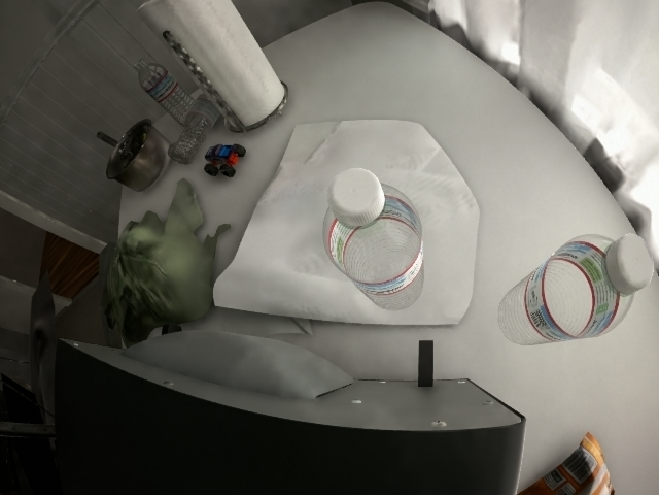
Q1. I want the one farther from the camera, the green cloth near (136,297) or the crumpled plastic bottle near (193,134).
A1. The crumpled plastic bottle

Q2. In this photo, does the spot at pixel (527,481) lie less than 0.08 metres from the point the shot was taken from? Yes or no?
A2. No

Q3. Which is the more distant of the water bottle near (395,249) and the metal saucepan near (139,177)?
A3. The metal saucepan

Q4. Which lies at the greater depth: the spot at pixel (347,282) or the spot at pixel (188,437)?
A4. The spot at pixel (347,282)

Q5. The spot at pixel (344,167) further away than the spot at pixel (543,480)? Yes or no?
A5. Yes

Q6. How far is the spot at pixel (494,71) from where the picture was taken?
A6. Approximately 0.36 metres

